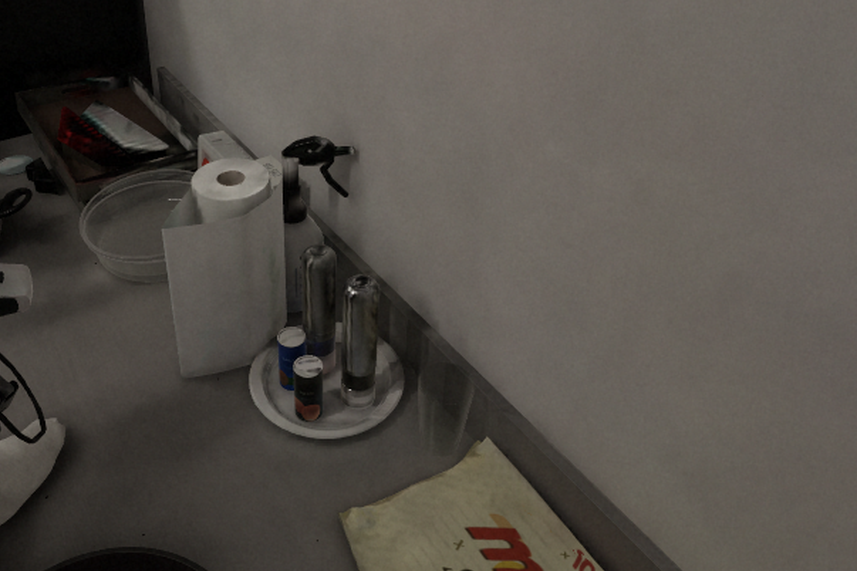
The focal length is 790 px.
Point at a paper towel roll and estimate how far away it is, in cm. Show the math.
Location: (249, 286)
Edge pixels: (220, 159), (227, 370)
Size in the image = √((227 - 220)² + (370 - 159)²) = 211 px
Actual size ≈ 32.0 cm
Depth = focal length × actual size / size in the image = 790 × 32.0 / 211 = 119.8 cm
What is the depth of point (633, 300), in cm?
78.4
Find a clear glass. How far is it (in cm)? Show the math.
Location: (441, 398)
Edge pixels: (446, 362), (446, 455)
Size in the image = 455 - 362 = 93 px
Actual size ≈ 12.6 cm
Depth = focal length × actual size / size in the image = 790 × 12.6 / 93 = 107.0 cm
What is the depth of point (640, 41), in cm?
69.0
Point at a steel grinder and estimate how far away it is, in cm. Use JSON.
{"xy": [364, 307], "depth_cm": 102.6}
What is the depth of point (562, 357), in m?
0.904
